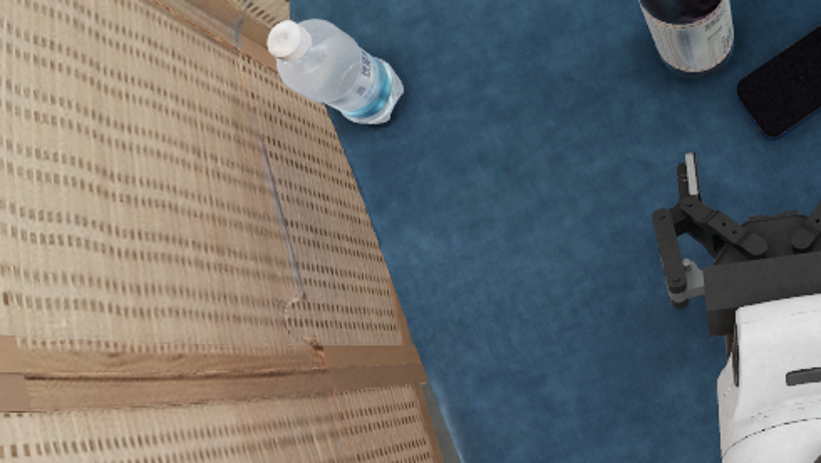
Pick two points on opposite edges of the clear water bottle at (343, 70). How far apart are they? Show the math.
Real size ≈ 5.4 cm
Edges: (325, 103), (358, 45)
Size in pixels = √((358 - 325)² + (103 - 45)²) = 67 px
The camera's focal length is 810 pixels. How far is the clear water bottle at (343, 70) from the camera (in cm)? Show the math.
Distance = focal length · real size / size in pixels = 810 · 5.4 / 67 = 65.3 cm
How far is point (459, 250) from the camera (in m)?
0.69
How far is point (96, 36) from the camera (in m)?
0.84
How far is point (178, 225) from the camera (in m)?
0.90
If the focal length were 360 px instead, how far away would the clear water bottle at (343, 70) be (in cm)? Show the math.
Distance = focal length · real size / size in pixels = 360 · 5.4 / 67 = 29.0 cm
